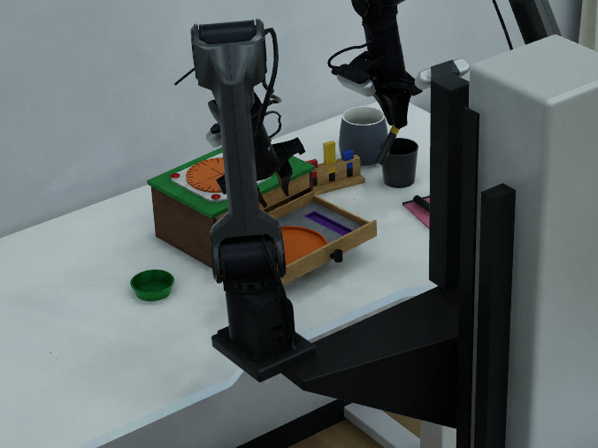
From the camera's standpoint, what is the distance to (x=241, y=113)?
6.560 ft

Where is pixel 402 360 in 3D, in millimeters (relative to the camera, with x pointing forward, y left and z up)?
(2106, -141, -187)

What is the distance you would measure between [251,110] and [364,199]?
0.542 m

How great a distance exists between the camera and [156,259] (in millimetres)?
2618

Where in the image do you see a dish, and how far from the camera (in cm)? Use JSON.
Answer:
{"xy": [153, 279], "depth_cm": 255.2}

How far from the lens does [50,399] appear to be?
2.285 metres

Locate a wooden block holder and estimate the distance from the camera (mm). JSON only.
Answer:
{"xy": [337, 177], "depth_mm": 2807}

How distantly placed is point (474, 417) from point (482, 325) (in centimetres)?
20.6

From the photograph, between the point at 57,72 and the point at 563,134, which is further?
the point at 57,72

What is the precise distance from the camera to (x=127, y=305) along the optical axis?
2.498 metres

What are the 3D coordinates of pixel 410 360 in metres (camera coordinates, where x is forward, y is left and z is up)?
(2.111, -0.153, -0.186)

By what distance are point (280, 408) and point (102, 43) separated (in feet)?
3.268

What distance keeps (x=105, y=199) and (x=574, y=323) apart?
1.087 meters

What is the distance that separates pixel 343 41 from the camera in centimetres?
302.5

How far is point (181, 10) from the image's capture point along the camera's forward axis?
276.2 cm

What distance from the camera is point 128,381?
231.8cm

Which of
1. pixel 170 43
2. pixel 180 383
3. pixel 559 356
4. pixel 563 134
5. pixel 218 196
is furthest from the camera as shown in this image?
pixel 170 43

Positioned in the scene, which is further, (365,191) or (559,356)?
(365,191)

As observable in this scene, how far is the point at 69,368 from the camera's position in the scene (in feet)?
7.714
